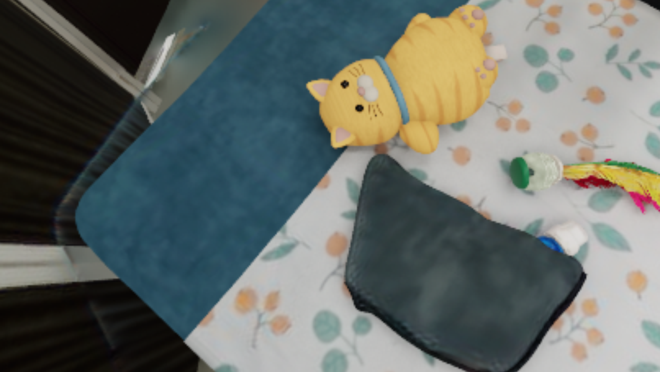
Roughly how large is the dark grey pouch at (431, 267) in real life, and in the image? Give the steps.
Actual size ≈ 22.6 cm
Edges: (354, 225), (546, 330)
Size in pixels = sqrt((546 - 354)^2 + (330 - 225)^2) = 219 px
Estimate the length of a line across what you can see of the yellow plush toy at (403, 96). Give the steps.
Actual size ≈ 19.4 cm
Edges: (330, 142), (482, 47)
Size in pixels = sqrt((482 - 330)^2 + (142 - 47)^2) = 179 px
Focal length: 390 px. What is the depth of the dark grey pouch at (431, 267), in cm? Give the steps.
Depth = focal length * actual size / size in pixels = 390 * 22.6 / 219 = 40.2 cm
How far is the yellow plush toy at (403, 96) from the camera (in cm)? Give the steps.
Depth = focal length * actual size / size in pixels = 390 * 19.4 / 179 = 42.3 cm
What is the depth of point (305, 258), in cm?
45.1
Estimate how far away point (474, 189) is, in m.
0.468
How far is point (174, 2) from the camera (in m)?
1.428
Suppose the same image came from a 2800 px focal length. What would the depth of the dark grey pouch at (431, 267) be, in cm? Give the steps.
Depth = focal length * actual size / size in pixels = 2800 * 22.6 / 219 = 288.9 cm
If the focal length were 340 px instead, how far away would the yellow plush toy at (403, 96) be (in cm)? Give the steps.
Depth = focal length * actual size / size in pixels = 340 * 19.4 / 179 = 36.8 cm
